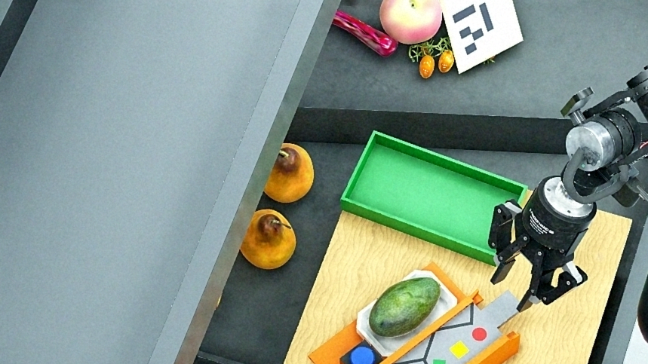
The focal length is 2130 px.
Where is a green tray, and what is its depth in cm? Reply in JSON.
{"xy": [409, 187], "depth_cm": 272.3}
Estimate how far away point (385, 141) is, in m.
2.74
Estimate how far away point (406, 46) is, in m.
2.93
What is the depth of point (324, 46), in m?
2.93
